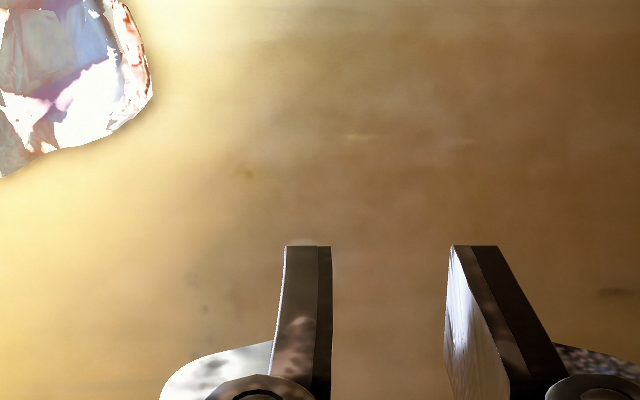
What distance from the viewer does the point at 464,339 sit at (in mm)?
105

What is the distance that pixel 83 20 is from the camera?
0.754ft

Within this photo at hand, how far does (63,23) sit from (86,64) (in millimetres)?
15

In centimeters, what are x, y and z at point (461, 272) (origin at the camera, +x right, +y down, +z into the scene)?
(2.0, 1.0, 10.6)

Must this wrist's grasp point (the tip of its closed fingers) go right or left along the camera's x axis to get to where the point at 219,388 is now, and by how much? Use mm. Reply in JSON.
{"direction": "left", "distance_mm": 21}

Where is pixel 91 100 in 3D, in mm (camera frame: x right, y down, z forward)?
(-70, -30, 231)

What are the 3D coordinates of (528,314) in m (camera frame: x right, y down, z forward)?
(0.026, 0.014, 0.093)

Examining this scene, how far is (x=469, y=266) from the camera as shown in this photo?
0.11 metres

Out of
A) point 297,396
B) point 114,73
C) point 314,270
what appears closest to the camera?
point 297,396

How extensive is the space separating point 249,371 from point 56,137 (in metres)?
0.17

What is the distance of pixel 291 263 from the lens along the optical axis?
107 mm

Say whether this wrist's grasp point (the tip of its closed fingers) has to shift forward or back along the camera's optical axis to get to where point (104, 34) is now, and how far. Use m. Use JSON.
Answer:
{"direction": "forward", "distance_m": 0.110}

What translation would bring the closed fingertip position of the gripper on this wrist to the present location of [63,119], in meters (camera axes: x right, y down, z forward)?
(-0.090, -0.041, 0.115)

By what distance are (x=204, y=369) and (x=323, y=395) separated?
0.02 meters

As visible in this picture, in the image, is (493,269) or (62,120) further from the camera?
(62,120)

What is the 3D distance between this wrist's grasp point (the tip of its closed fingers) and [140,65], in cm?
14.8

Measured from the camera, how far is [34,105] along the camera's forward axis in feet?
0.76

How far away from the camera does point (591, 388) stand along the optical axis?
2.94 inches

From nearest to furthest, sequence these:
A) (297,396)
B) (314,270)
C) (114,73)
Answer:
(297,396) < (314,270) < (114,73)

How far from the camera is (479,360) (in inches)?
3.76

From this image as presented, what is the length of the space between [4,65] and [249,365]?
0.18 m

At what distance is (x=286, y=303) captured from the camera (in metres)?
0.10

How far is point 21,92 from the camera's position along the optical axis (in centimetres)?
23.2

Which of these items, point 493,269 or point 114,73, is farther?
point 114,73

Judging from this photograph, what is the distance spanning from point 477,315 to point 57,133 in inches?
6.96
